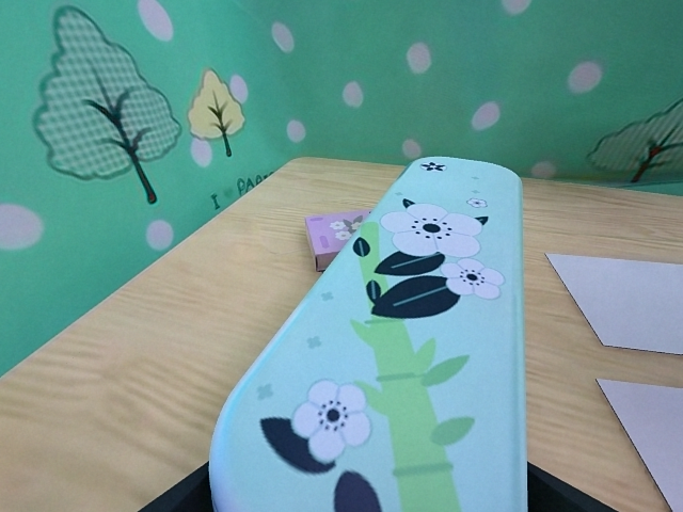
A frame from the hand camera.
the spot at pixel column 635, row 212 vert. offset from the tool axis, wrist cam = Up by 3 inches.
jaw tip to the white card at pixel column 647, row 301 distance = 9 inches.
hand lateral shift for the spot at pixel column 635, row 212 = Right by 11 inches.
